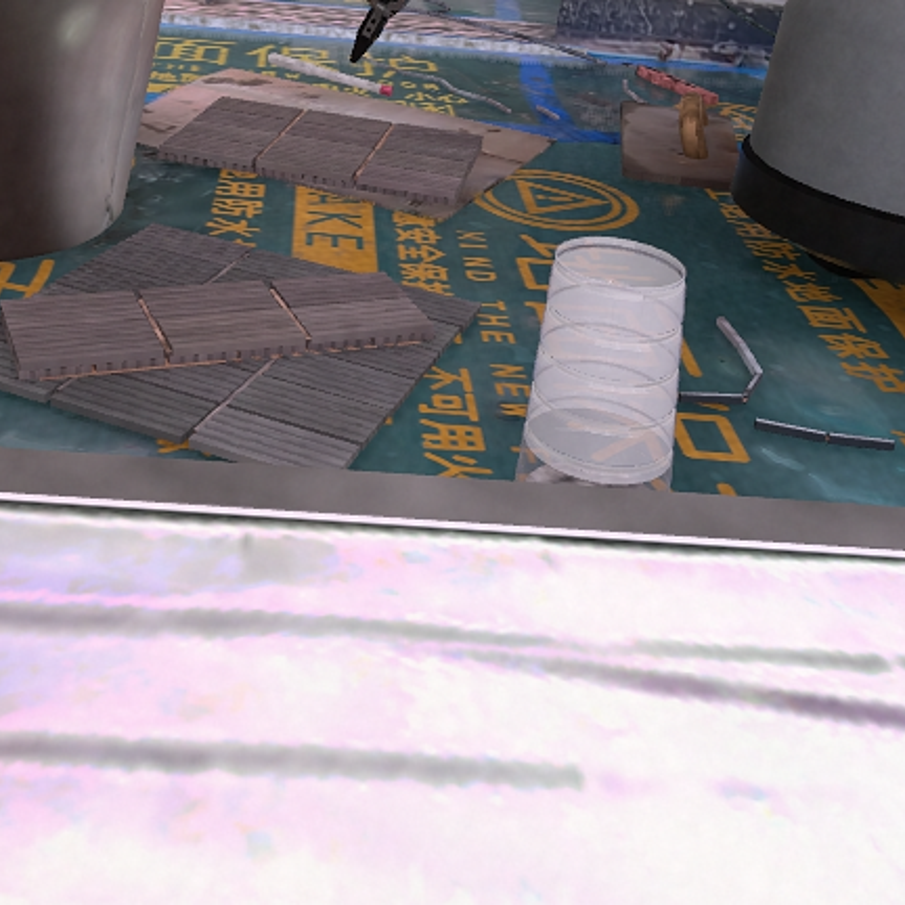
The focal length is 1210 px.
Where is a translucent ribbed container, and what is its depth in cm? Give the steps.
Location: (577, 440)
Edges: (536, 357), (678, 368)
Size in the image = sqrt((678 - 536)^2 + (368 - 357)^2) = 142 px
True size: about 7.6 cm
Depth = focal length * true size / size in the image = 1210 * 7.6 / 142 = 64.8 cm
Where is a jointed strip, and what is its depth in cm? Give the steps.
Location: (862, 440)
Edges: (754, 425), (894, 447)
Size in the image = sqrt((894 - 754)^2 + (447 - 425)^2) = 142 px
True size: about 9.2 cm
Depth = focal length * true size / size in the image = 1210 * 9.2 / 142 = 78.4 cm
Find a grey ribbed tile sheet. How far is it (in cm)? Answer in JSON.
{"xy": [206, 409], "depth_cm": 76.7}
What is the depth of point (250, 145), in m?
1.20
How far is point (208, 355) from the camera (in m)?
0.82
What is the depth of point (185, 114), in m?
1.31
